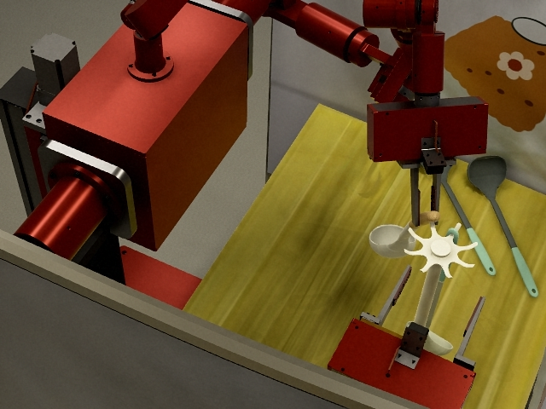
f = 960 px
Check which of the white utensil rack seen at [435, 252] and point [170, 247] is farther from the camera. point [170, 247]
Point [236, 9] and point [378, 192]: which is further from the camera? point [378, 192]
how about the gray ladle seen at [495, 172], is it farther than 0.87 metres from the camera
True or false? true
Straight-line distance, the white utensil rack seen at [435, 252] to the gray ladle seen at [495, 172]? 0.68 metres
